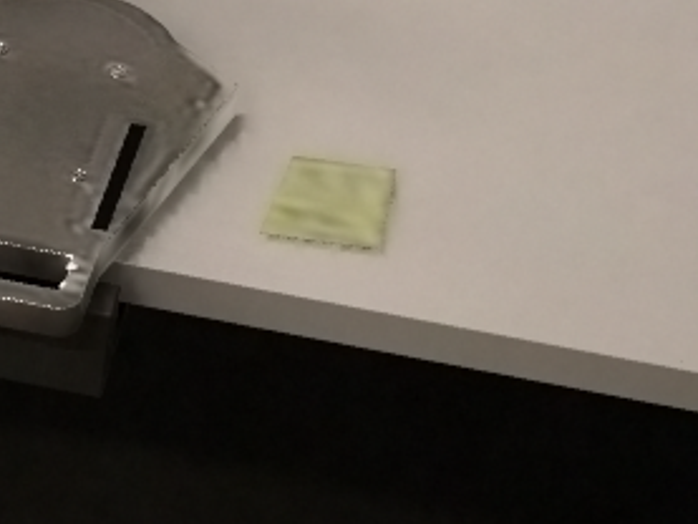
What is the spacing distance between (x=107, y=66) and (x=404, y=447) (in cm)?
85.3

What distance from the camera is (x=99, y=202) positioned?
10.519 feet

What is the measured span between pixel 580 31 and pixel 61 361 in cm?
40.0

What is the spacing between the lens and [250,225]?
3234 millimetres

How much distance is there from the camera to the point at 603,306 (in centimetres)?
320.5

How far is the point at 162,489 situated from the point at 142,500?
1.8 cm

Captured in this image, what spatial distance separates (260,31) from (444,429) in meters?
0.797

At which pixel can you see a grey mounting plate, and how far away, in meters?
(41, 129), 3.252 meters

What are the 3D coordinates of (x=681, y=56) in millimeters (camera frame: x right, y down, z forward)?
(191, -118, 3385)

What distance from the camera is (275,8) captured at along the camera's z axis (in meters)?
3.388

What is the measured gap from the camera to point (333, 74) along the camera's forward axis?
10.975ft

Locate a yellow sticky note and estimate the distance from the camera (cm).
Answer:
[338,205], 325.0 cm

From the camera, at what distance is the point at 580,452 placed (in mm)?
4112

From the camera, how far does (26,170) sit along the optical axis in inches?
126.90

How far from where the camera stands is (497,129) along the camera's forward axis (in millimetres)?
3318

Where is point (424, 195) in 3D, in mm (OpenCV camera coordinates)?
(42, -37, 3267)
